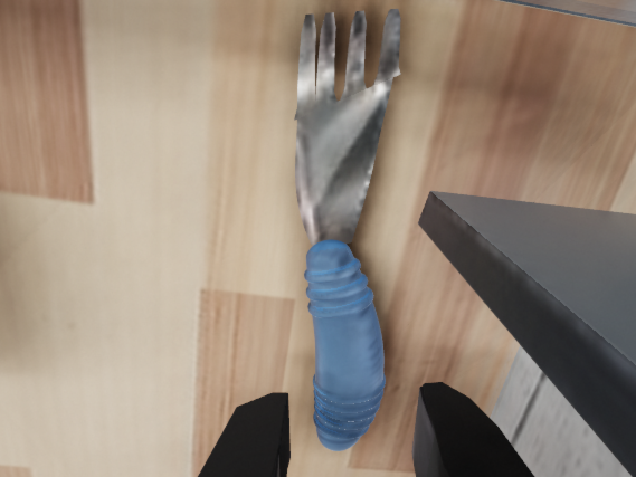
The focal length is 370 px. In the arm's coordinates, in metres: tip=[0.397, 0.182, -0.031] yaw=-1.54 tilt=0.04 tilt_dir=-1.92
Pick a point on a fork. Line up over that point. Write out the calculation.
Fork: at (337, 314)
Going straight down, the gripper lands at: (343, 387)
Offset right in the picture ≈ -0.002 m
Offset up in the picture ≈ 0.027 m
Picture right, in the arm's axes = (cos(yaw), sin(yaw)) = (cos(-1.54), sin(-1.54)) = (0.031, -1.000)
Picture up, in the arm's axes = (-sin(yaw), cos(yaw)) = (1.000, 0.031)
Move = offset right · picture right + offset up · picture up = -0.002 · (0.031, -1.000) + 0.027 · (1.000, 0.031) = (0.027, 0.003) m
New position = tip + move = (0.397, 0.182) + (0.027, 0.003) = (0.424, 0.185) m
Distance to move = √(0.027² + 0.003²) = 0.027 m
Already lined up (within 0.02 m)? 0.027 ≥ 0.02, so no
